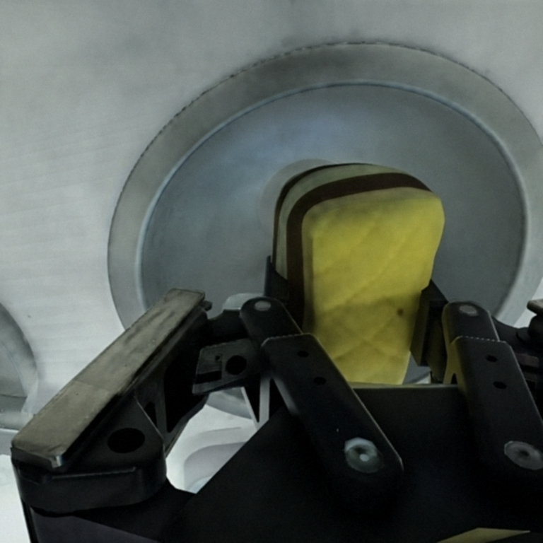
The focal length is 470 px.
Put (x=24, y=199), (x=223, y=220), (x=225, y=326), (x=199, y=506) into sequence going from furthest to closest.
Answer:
(x=223, y=220)
(x=24, y=199)
(x=225, y=326)
(x=199, y=506)

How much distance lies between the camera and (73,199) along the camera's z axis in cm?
15.3

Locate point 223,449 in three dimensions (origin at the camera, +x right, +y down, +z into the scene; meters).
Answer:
(-0.023, 0.086, 0.228)

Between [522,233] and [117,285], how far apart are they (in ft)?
0.488

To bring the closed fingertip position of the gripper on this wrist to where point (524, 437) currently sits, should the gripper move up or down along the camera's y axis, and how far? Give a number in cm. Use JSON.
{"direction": "down", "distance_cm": 2.4}

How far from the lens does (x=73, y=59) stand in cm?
13.0

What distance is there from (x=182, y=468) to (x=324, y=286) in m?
0.153

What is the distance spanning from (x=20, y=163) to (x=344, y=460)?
0.426 ft

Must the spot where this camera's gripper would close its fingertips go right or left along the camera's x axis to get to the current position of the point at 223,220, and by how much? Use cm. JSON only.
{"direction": "left", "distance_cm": 4.7}

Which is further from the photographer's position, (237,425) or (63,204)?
(237,425)

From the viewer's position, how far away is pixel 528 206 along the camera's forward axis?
0.166 m

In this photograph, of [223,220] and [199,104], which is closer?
[199,104]

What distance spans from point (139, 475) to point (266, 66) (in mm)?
109

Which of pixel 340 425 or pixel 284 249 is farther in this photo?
pixel 284 249

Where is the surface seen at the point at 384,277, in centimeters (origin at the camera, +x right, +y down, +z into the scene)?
(3.2, 0.2, 13.4)

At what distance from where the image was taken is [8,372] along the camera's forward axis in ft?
0.579

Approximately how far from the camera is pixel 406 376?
8.61 inches

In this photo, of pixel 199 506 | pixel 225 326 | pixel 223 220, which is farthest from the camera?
pixel 223 220

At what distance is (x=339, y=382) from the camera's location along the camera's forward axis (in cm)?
8.9

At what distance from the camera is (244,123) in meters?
0.180

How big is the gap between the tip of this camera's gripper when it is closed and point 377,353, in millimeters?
38

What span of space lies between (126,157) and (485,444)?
0.123 m

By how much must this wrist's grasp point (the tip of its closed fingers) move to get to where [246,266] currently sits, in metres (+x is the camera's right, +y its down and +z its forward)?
(-0.037, -0.005, 0.064)

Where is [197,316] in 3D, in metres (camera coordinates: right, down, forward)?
(-0.018, 0.011, 0.116)

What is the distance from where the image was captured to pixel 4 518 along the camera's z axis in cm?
25.0

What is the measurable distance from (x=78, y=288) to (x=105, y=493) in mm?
111

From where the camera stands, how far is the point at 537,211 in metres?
0.167
